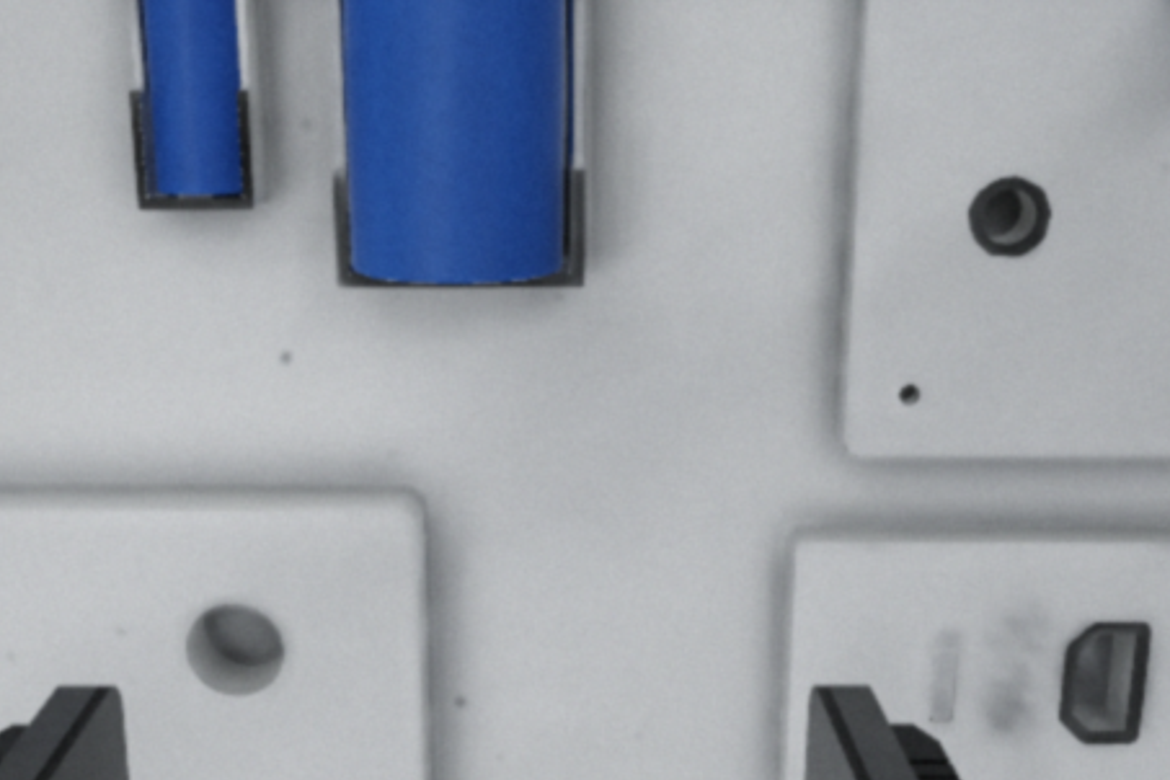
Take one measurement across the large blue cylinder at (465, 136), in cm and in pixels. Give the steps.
Real size ≈ 3.2 cm
Opposite edges: (348, 136), (564, 136)
Apparent size = 564 - 348 = 216 px
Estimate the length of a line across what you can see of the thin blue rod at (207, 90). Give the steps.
Real size ≈ 1.4 cm
Opposite edges: (150, 94), (239, 89)
Apparent size = sqrt((239 - 150)^2 + (94 - 89)^2) = 89 px
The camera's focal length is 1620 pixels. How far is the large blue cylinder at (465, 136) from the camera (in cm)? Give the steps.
Distance = focal length * real size / apparent size = 1620 * 3.2 / 216 = 24.0 cm
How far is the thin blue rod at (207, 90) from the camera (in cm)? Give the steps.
Distance = focal length * real size / apparent size = 1620 * 1.4 / 89 = 25.5 cm
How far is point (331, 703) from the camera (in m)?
0.28
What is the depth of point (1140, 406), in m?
0.27
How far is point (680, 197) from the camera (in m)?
0.27
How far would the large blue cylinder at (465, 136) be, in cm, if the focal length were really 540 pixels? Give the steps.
Distance = focal length * real size / apparent size = 540 * 3.2 / 216 = 8.0 cm
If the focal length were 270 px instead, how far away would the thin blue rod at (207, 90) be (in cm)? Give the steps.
Distance = focal length * real size / apparent size = 270 * 1.4 / 89 = 4.2 cm
